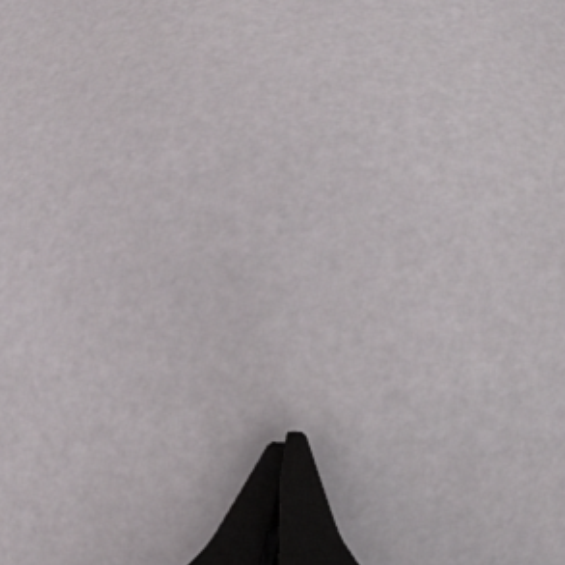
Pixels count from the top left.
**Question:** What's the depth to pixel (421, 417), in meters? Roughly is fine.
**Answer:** About 0.11 m.

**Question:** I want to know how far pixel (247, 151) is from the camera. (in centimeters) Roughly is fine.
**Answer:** The camera is 13 cm from pixel (247, 151).

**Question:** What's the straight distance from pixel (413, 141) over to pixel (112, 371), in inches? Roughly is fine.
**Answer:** Approximately 4 in.

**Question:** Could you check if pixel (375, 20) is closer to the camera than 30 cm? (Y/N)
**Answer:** Y.

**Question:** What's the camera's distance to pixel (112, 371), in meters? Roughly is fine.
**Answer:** Roughly 0.11 m.

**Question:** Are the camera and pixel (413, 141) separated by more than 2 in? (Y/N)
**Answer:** Y.

